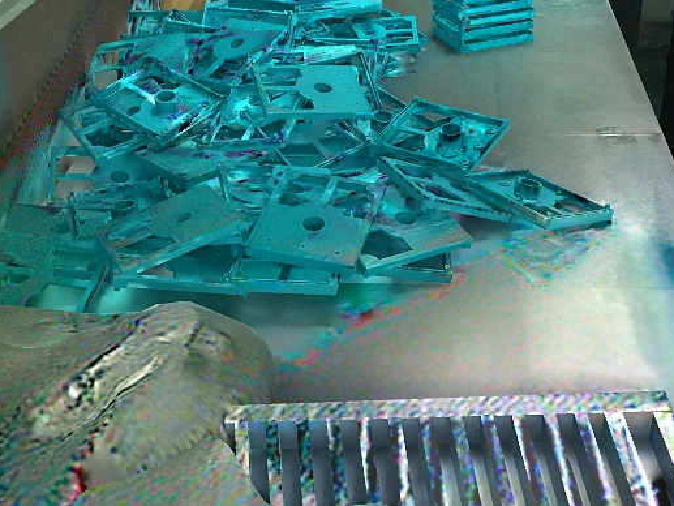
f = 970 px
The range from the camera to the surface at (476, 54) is 1342 millimeters.
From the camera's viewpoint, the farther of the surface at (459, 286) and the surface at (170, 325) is the surface at (459, 286).
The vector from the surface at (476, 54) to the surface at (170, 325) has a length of 774 millimeters.
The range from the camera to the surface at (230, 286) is 821 millimeters.
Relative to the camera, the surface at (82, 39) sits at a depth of 1107 millimeters.
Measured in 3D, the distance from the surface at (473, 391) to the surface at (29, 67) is 550 millimeters.
